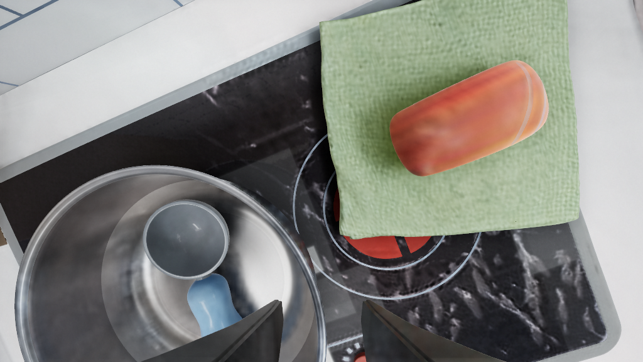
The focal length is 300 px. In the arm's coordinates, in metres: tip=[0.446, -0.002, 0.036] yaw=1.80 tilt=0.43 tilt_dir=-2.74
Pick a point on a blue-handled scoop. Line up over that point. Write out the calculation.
Blue-handled scoop: at (179, 252)
Spot straight below the gripper: (328, 267)
Offset right in the image ~ -0.071 m
Offset up in the image ~ 0.010 m
Image right, in the arm's axes = (cos(yaw), sin(yaw)) = (cos(1.80), sin(1.80)) = (-0.227, 0.974)
Image up, in the arm's axes = (-sin(yaw), cos(yaw)) = (-0.974, -0.227)
Move = offset right * image right + offset up * image up = -0.071 * (-0.227, 0.974) + 0.010 * (-0.974, -0.227) = (0.006, -0.071) m
Goal = tip + move = (0.446, -0.002) + (0.006, -0.071) = (0.452, -0.073) m
Distance to move = sqrt(0.006**2 + (-0.071)**2) = 0.071 m
Lined up before the move (within 0.02 m)? 0.071 >= 0.02, so no
